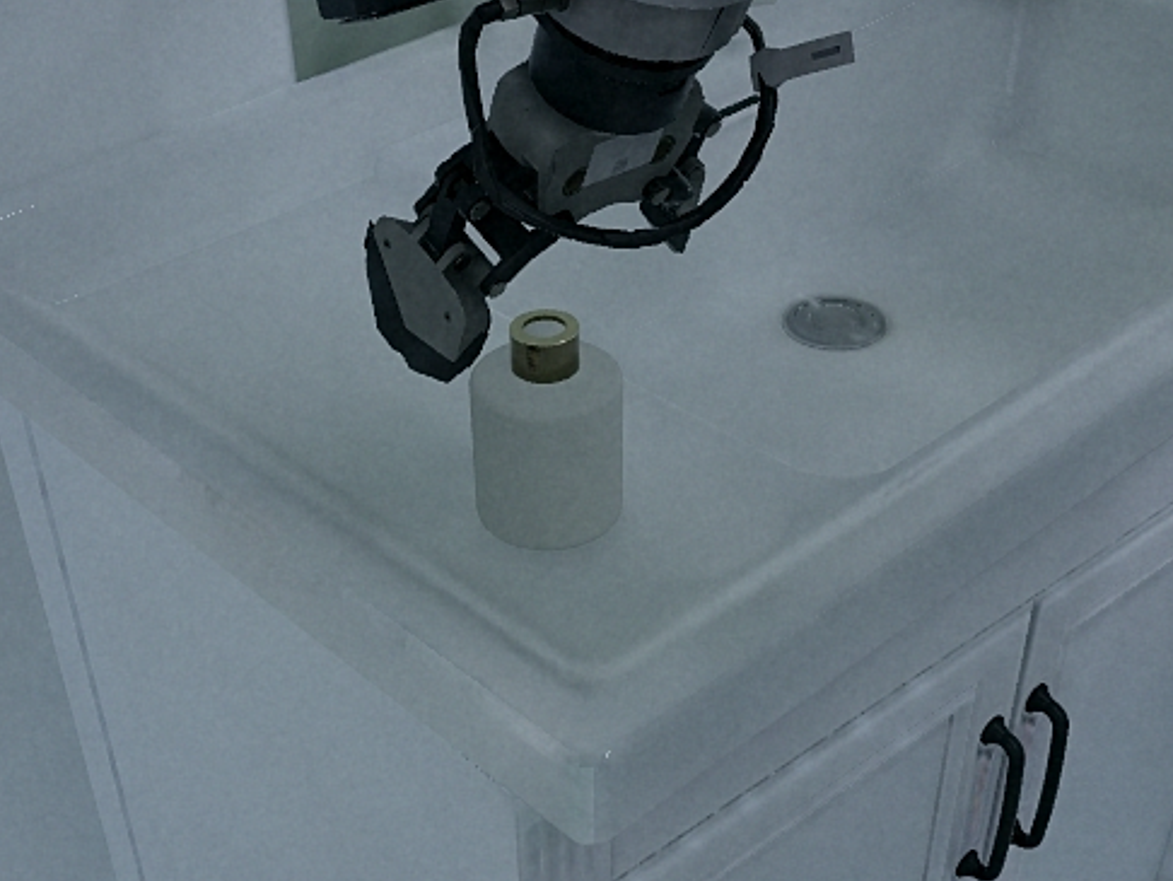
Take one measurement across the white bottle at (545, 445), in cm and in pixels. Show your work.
Actual size ~ 6.4 cm
Edges: (473, 445), (622, 445)
Size in the image = 622 - 473 = 149 px
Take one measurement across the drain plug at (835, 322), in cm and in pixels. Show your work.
Actual size ~ 6.9 cm
Edges: (782, 322), (888, 322)
Size in the image = 888 - 782 = 106 px
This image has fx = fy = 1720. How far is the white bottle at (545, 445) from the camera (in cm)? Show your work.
Depth = focal length * actual size / size in the image = 1720 * 6.4 / 149 = 73.9 cm
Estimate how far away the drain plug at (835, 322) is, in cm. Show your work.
Depth = focal length * actual size / size in the image = 1720 * 6.9 / 106 = 112.0 cm
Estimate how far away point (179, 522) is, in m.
0.81
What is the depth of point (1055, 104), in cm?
127.0
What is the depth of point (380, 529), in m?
0.77
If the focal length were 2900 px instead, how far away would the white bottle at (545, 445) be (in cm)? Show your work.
Depth = focal length * actual size / size in the image = 2900 * 6.4 / 149 = 124.6 cm
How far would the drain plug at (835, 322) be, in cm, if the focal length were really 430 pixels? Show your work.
Depth = focal length * actual size / size in the image = 430 * 6.9 / 106 = 28.0 cm
